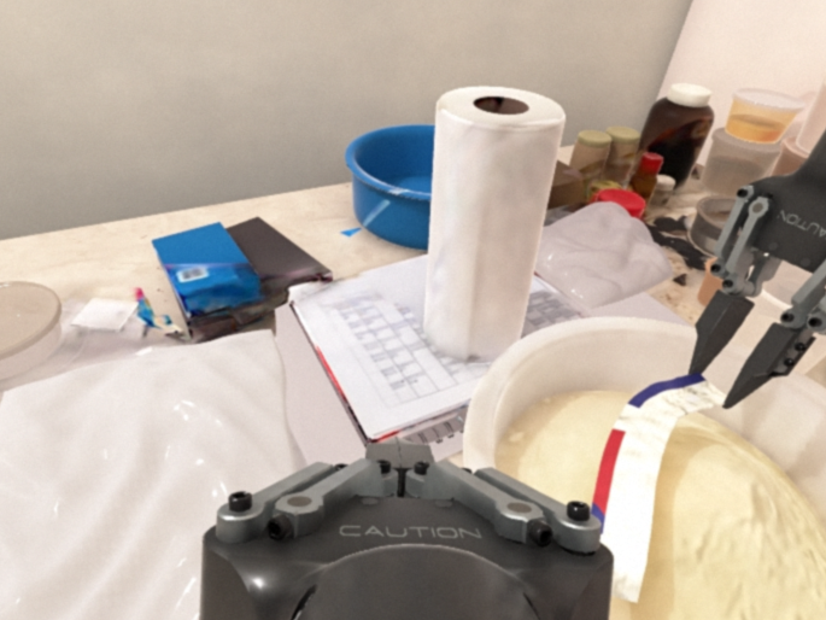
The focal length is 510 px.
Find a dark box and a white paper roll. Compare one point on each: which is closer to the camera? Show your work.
Dark box: at (288, 272), depth ≈ 57.4 cm
White paper roll: at (499, 134), depth ≈ 36.3 cm
Compare the depths: 36.3 < 57.4
Closer: white paper roll
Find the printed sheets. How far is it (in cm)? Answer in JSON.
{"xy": [400, 390], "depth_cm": 46.8}
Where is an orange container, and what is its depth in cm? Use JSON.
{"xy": [747, 122], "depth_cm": 81.6}
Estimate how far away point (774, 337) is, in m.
0.280
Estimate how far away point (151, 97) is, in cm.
79.1
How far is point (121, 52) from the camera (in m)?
0.742
